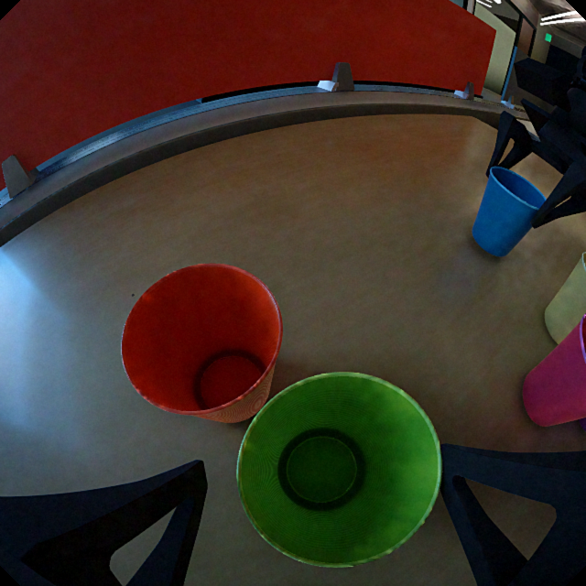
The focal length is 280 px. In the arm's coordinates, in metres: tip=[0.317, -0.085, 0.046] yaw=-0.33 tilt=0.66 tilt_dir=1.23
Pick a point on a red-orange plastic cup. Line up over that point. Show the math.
Red-orange plastic cup: pixel (204, 367)
Spot straight below the gripper: (311, 472)
Gap right in the image ≈ -0.075 m
Gap up in the image ≈ 0.071 m
Image right, in the arm's axes = (cos(yaw), sin(yaw)) = (cos(-0.33), sin(-0.33)) = (0.946, -0.324)
Image up, in the arm's axes = (-sin(yaw), cos(yaw)) = (0.324, 0.946)
Move = gap right × image right + gap up × image up = -0.075 × (0.946, -0.324) + 0.071 × (0.324, 0.946) = (-0.048, 0.091) m
Goal = tip + move = (0.317, -0.085) + (-0.048, 0.091) = (0.269, 0.006) m
Distance to move = √((-0.048)² + 0.091²) = 0.103 m
Lined up before the move (within 0.02 m)? 0.103 ≥ 0.02, so no
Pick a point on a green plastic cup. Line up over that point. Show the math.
Green plastic cup: pixel (380, 473)
Spot straight below the gripper: (311, 472)
Gap right in the image ≈ 0.036 m
Gap up in the image ≈ -0.003 m
Image right, in the arm's axes = (cos(yaw), sin(yaw)) = (cos(-0.33), sin(-0.33)) = (0.946, -0.324)
Image up, in the arm's axes = (-sin(yaw), cos(yaw)) = (0.324, 0.946)
Move = gap right × image right + gap up × image up = 0.036 × (0.946, -0.324) + (-0.003) × (0.324, 0.946) = (0.033, -0.015) m
Goal = tip + move = (0.317, -0.085) + (0.033, -0.015) = (0.350, -0.100) m
Distance to move = √(0.033² + (-0.015)²) = 0.036 m
Lined up before the move (within 0.02 m)? 0.036 ≥ 0.02, so no
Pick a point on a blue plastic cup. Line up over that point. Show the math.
Blue plastic cup: pixel (512, 195)
Spot straight below the gripper: (311, 472)
Gap right in the image ≈ 0.192 m
Gap up in the image ≈ 0.187 m
Image right, in the arm's axes = (cos(yaw), sin(yaw)) = (cos(-0.33), sin(-0.33)) = (0.946, -0.324)
Image up, in the arm's axes = (-sin(yaw), cos(yaw)) = (0.324, 0.946)
Move = gap right × image right + gap up × image up = 0.192 × (0.946, -0.324) + 0.187 × (0.324, 0.946) = (0.242, 0.115) m
Goal = tip + move = (0.317, -0.085) + (0.242, 0.115) = (0.559, 0.030) m
Distance to move = √(0.242² + 0.115²) = 0.268 m
Lined up before the move (within 0.02 m)? 0.268 ≥ 0.02, so no
